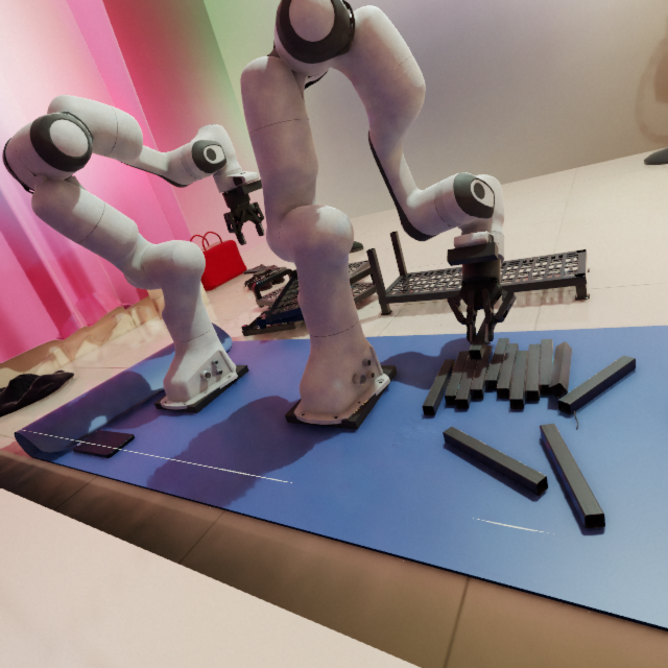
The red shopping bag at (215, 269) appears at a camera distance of 2.48 metres.
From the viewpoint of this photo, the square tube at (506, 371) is 0.78 metres away.
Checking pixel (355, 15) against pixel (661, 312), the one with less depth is pixel (355, 15).
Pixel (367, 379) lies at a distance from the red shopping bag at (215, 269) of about 1.85 metres.
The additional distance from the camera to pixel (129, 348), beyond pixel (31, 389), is 0.30 metres.
